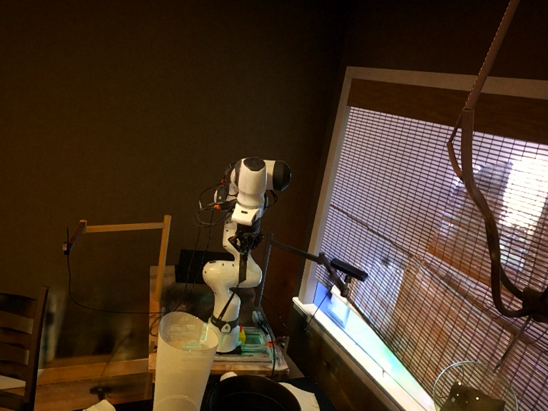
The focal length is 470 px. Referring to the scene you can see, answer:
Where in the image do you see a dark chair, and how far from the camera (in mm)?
(28, 371), 1766 mm

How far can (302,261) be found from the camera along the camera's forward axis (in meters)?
3.30

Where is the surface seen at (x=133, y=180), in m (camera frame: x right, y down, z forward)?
(-0.798, -0.140, 2.647)

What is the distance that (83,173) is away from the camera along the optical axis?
2519 millimetres

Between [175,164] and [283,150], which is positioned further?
[283,150]

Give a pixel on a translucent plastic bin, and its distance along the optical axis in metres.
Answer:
[176,330], 1.690 metres

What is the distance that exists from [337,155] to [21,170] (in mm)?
1808

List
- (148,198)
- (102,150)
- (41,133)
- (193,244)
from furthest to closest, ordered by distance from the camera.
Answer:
(193,244), (148,198), (102,150), (41,133)

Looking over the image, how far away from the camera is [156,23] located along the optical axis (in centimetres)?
245.3

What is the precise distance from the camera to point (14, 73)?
224.6 centimetres

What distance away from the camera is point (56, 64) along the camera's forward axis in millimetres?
2310

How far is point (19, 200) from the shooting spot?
7.942ft

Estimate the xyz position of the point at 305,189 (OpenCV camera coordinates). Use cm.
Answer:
(21.1, -10.9, 316.7)

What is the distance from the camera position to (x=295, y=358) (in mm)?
3322

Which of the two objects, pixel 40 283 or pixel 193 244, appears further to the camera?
pixel 193 244

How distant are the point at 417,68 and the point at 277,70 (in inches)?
33.49

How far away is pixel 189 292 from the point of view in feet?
8.51

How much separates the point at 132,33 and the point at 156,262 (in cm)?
131.5

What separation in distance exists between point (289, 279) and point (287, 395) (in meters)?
1.90
